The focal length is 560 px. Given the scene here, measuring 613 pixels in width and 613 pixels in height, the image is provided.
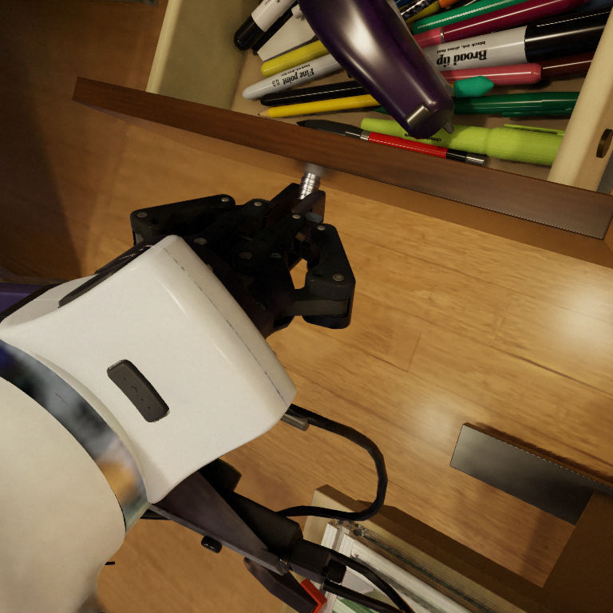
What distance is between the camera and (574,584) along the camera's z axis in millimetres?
680

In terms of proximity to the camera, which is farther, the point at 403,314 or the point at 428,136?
the point at 403,314

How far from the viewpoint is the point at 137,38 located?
6.582 feet

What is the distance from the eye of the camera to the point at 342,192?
151.7 centimetres

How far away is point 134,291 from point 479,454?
1159 mm

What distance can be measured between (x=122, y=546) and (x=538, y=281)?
5.296 ft

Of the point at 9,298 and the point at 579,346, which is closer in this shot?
the point at 579,346

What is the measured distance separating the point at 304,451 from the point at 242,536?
4.402 ft

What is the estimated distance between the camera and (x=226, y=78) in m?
0.444

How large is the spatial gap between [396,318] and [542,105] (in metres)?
1.117

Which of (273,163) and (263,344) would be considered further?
(273,163)

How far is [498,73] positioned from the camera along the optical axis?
0.321 m

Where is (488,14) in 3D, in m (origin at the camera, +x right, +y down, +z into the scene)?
(0.105, -0.167, 0.323)

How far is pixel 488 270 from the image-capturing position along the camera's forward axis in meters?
1.294

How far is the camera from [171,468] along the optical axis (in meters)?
0.176

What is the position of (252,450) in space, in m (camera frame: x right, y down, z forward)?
(-0.158, 0.423, 1.650)

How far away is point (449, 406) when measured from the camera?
1332mm

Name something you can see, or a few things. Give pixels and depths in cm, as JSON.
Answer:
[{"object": "purple stapler", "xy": [389, 76], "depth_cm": 30.7}, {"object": "fine point marker", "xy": [302, 73], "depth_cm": 40.4}, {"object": "lime highlighter", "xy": [460, 141], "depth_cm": 33.5}]
